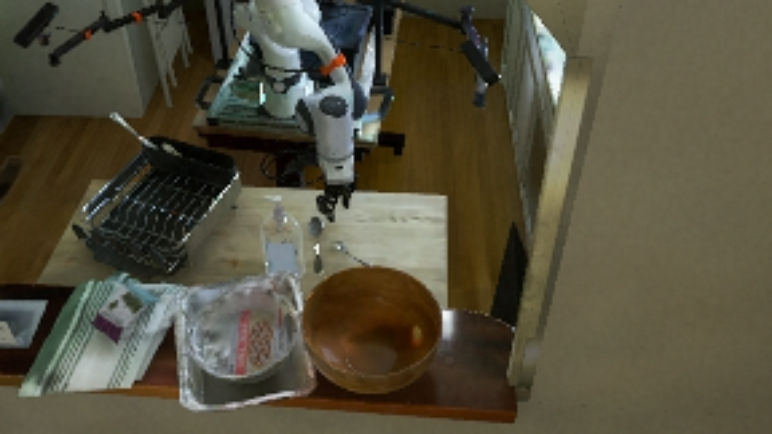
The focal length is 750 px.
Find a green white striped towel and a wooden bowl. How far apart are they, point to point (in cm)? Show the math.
Green white striped towel: pixel (76, 349), depth ≈ 159.4 cm
Wooden bowl: pixel (381, 312), depth ≈ 161.0 cm
Offset across the image ≈ 65.2 cm
Depth offset = 161.0 - 159.4 = 1.6 cm
Total distance = sqrt(offset across the image^2 + depth offset^2) = sqrt(65.2^2 + 1.6^2) = 65.2 cm
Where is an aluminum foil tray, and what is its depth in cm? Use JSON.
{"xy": [234, 395], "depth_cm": 150.0}
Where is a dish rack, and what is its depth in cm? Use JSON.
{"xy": [113, 186], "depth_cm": 211.0}
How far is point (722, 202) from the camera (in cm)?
114.0
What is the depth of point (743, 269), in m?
1.224
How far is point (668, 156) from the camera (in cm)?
109.6
